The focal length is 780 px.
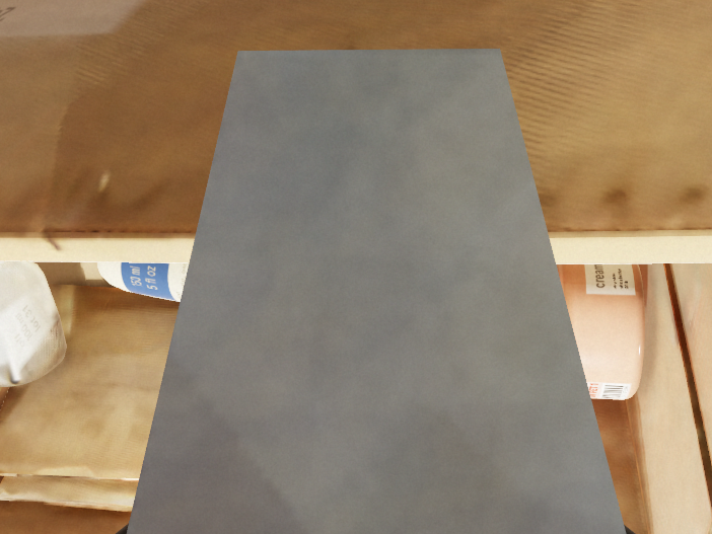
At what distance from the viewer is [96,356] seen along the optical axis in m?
0.567

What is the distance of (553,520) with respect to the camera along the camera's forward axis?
0.083 meters

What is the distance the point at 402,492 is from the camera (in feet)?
0.282

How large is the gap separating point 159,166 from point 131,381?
32.3 cm

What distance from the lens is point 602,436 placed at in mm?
504

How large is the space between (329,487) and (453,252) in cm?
4.2

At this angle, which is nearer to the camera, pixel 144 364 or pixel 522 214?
pixel 522 214

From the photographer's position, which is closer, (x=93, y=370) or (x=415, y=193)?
(x=415, y=193)

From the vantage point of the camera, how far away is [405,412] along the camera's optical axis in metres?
0.094

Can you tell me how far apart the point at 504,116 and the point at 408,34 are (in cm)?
18.3

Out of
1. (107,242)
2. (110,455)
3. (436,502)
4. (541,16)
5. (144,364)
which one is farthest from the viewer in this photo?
(144,364)

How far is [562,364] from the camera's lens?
9.9cm

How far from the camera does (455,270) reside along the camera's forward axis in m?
0.111

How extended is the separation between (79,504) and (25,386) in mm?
108

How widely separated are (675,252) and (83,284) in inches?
19.67

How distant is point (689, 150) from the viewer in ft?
0.770

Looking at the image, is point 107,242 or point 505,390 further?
point 107,242

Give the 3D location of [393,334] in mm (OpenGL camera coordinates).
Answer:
(5, -9, -103)

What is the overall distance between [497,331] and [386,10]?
0.255 meters

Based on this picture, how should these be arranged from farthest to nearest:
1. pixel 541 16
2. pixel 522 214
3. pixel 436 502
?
pixel 541 16
pixel 522 214
pixel 436 502

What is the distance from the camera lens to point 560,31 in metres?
0.299

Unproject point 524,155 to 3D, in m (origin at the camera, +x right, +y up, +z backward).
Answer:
(0.028, 0.019, -0.131)

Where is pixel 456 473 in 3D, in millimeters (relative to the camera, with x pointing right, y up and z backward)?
(11, -23, -87)
